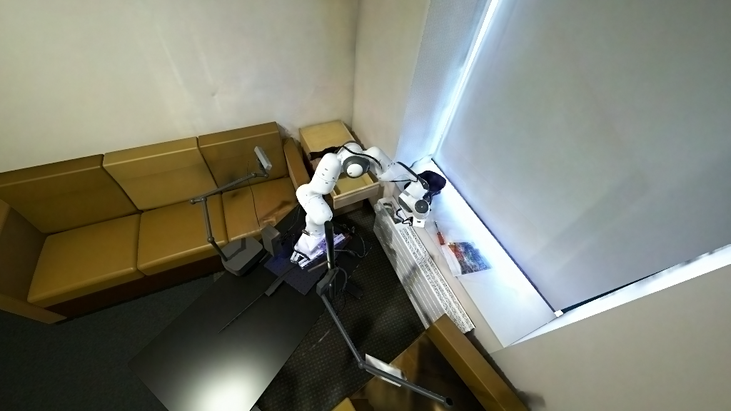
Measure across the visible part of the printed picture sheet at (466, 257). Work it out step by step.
True size ≈ 20.8 cm
Edge pixels: (463, 242), (470, 273)
Size in the image = √((470 − 463)² + (273 − 242)²) = 32 px
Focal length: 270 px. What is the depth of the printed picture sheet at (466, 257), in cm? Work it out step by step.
Distance from the camera = focal length × true size / size in the image = 270 × 20.8 / 32 = 175.5 cm
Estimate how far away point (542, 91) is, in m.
1.221
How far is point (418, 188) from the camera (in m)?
1.412
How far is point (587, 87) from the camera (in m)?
1.059
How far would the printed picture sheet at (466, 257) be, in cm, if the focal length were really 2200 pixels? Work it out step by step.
Distance from the camera = focal length × true size / size in the image = 2200 × 20.8 / 32 = 1430.0 cm
